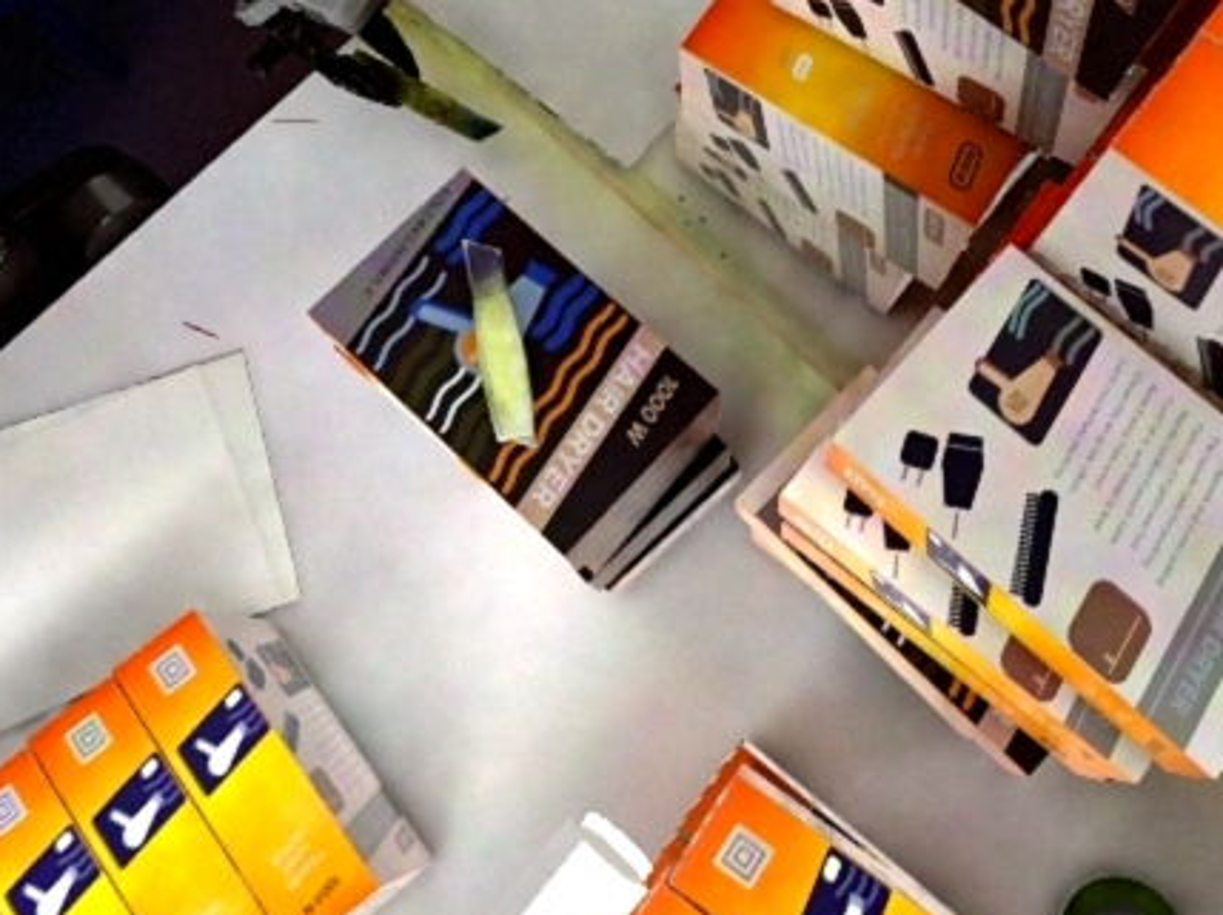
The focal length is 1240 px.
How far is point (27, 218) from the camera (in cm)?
91.7
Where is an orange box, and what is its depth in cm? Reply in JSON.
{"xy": [95, 748], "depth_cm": 67.2}
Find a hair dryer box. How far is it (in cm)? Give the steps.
Position in the image: (1059, 440)
Endpoints: (1006, 629), (1197, 394)
Apparent size = sqrt((1197 - 1006)**2 + (629 - 394)**2) = 303 px
Real size ~ 11.9 cm
Depth = focal length * real size / apparent size = 1240 * 11.9 / 303 = 48.7 cm
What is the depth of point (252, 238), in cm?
87.4
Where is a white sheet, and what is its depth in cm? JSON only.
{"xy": [75, 505], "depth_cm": 82.0}
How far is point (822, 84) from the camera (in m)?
0.659
